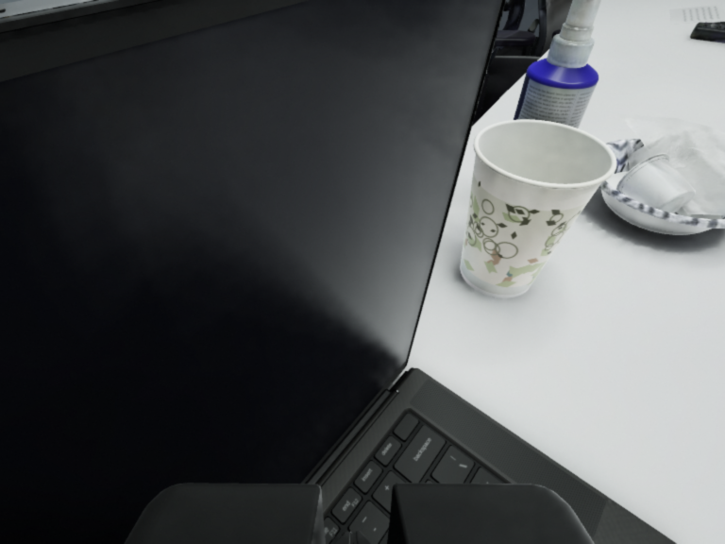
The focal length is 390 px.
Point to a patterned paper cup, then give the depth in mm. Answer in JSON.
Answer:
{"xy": [513, 172], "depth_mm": 319}

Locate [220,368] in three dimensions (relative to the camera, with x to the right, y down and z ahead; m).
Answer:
(-0.034, 0.023, 0.093)

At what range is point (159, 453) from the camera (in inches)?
3.54

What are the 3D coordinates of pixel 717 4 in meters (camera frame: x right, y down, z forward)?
(0.887, -0.670, 1.025)

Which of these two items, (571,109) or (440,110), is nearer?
(440,110)

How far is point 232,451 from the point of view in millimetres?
121

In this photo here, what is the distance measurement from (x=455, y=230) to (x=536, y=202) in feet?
0.452

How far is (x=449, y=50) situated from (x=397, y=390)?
0.637ft

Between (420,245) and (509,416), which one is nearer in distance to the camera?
(420,245)

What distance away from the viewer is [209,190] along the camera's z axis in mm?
64

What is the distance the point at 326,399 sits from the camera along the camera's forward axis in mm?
168

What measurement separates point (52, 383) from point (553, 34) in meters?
1.719

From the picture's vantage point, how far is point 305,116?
73 mm

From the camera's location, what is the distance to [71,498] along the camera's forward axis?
7.4cm

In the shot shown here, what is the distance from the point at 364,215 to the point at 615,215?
388 mm

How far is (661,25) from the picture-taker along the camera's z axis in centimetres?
89.1

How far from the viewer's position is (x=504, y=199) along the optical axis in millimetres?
258

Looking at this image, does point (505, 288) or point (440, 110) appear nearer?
point (440, 110)
